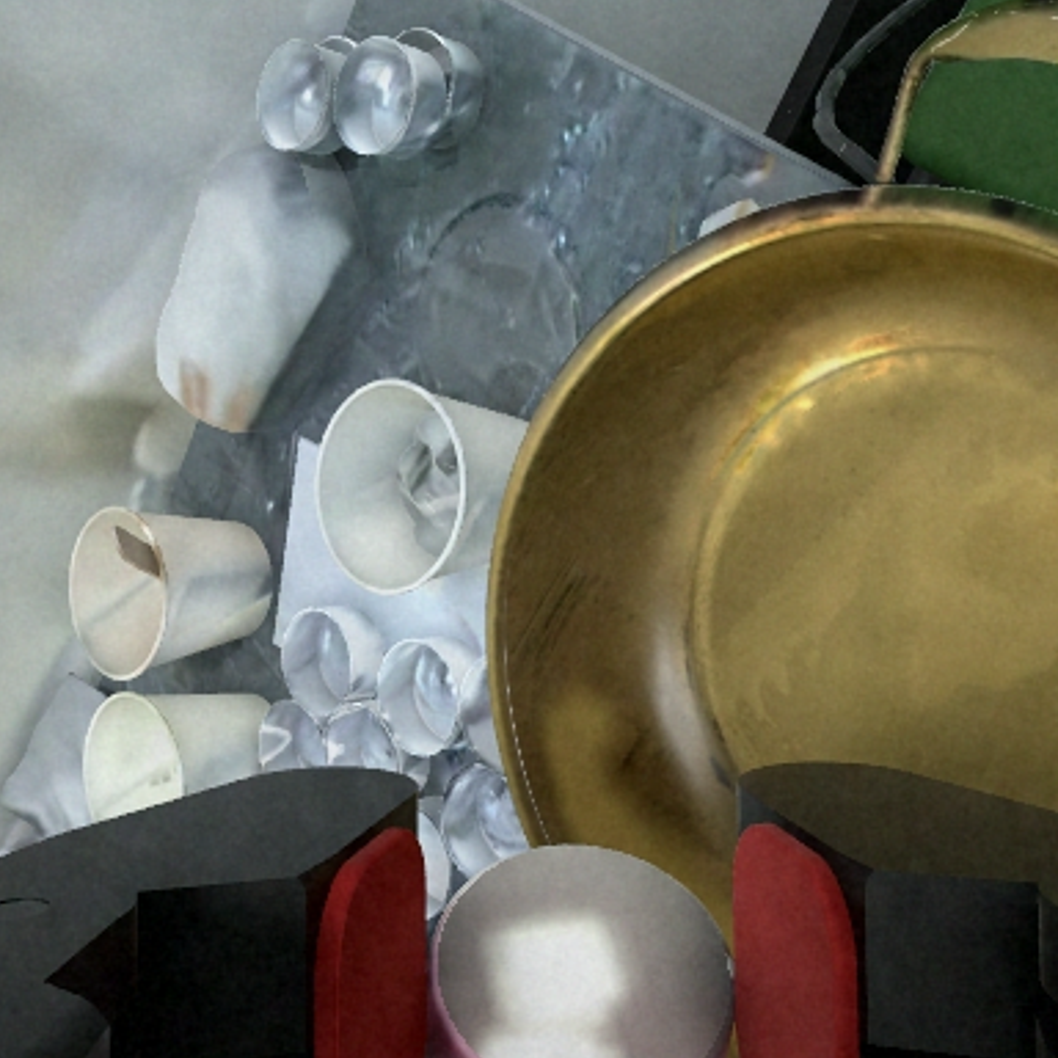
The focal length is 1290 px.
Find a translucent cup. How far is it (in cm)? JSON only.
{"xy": [315, 651], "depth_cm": 52.6}
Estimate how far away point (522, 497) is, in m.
0.314
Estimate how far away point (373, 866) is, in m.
0.141
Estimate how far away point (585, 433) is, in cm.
31.7
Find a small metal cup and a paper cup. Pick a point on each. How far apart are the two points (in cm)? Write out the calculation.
Small metal cup: pixel (398, 84), depth ≈ 47.5 cm
Paper cup: pixel (433, 480), depth ≈ 44.9 cm
Difference across the image ≈ 14.6 cm
Depth difference = 47.5 - 44.9 = 2.6 cm
Distance = sqrt(difference across the image^2 + depth difference^2) = sqrt(14.6^2 + 2.6^2) = 14.8 cm
